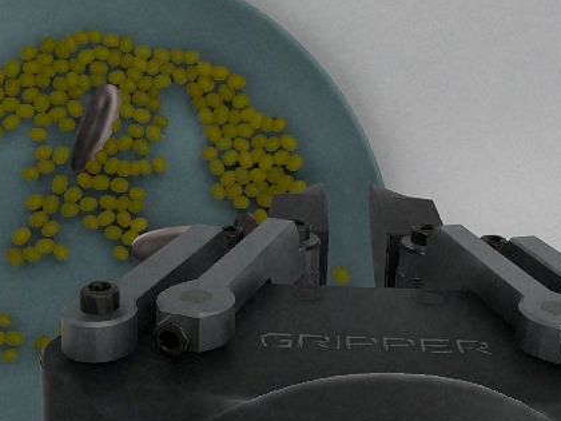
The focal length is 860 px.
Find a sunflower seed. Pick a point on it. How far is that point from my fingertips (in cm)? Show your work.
Where the fingertips would meet: at (345, 188), depth ≈ 23.5 cm
Sunflower seed: at (100, 99), depth ≈ 26.1 cm
Forward = object depth − fingertip depth = 26.1 − 23.5 = 2.6 cm
Right of the fingertips ≈ -7.4 cm
Down from the fingertips ≈ -2.5 cm
Distance = √(forward² + right² + down²) = √(2.6² + (-7.4)² + (-2.5)²) = 8.2 cm
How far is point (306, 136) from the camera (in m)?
0.258
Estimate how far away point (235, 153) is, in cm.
26.3
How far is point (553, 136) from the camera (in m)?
0.272
